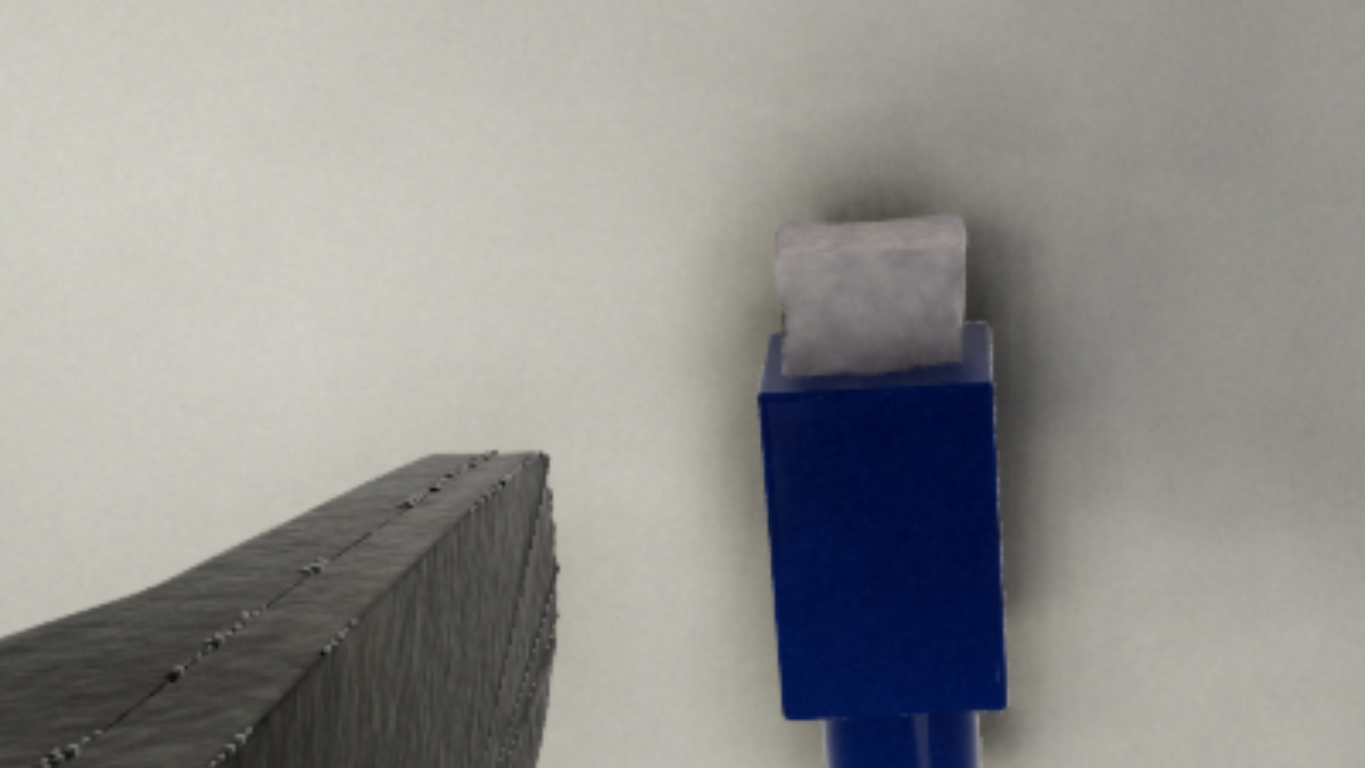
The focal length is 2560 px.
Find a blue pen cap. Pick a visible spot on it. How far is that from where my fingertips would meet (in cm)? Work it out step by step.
Where the fingertips would meet: pixel (1002, 469), depth ≈ 12.3 cm
Blue pen cap: pixel (854, 325), depth ≈ 15.2 cm
Ahead = object depth - fingertip depth = 15.2 - 12.3 = 2.9 cm
Right of the fingertips ≈ -0.8 cm
Down from the fingertips ≈ -0.7 cm
Total distance = sqrt(ahead^2 + right^2 + down^2) = sqrt(2.9^2 + (-0.8)^2 + (-0.7)^2) = 3.1 cm
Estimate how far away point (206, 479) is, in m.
0.165
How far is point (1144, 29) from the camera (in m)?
0.156
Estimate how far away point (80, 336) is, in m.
0.162
